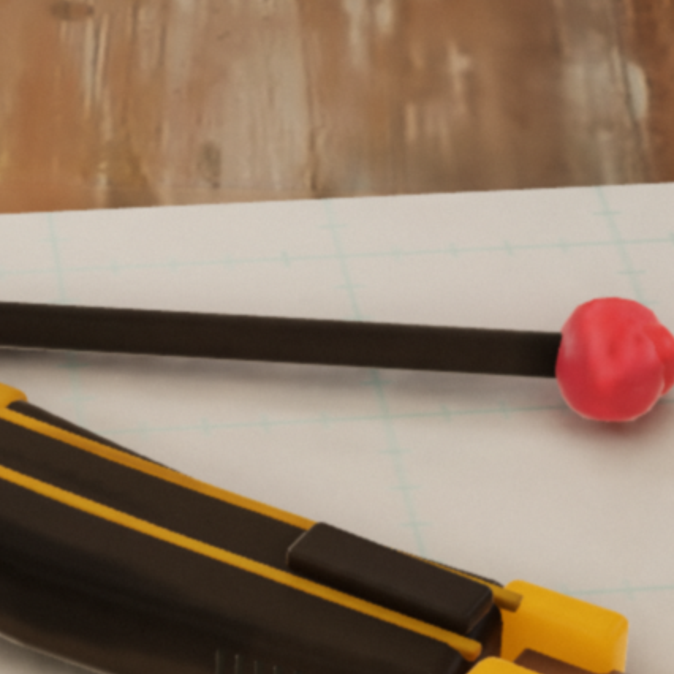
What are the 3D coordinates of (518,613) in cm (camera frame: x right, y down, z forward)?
(2.6, 4.0, 51.8)

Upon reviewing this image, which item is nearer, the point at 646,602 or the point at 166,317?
the point at 646,602

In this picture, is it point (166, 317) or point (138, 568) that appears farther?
point (166, 317)

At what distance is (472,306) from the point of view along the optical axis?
0.617 meters

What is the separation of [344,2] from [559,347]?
15.0 centimetres

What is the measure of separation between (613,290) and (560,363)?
0.041 meters

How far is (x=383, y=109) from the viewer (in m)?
0.682

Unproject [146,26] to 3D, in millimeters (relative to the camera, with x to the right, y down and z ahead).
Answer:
(-38, -61, 706)

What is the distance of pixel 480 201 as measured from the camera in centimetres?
64.6

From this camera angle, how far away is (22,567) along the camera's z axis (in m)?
0.523

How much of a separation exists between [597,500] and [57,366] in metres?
0.094

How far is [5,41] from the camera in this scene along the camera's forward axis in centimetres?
69.9

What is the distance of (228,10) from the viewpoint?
0.713m

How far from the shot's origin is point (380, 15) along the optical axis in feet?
2.339

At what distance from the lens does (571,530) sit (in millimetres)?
564

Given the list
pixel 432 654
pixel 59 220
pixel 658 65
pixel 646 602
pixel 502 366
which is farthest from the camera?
pixel 658 65

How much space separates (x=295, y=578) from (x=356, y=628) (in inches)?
0.56
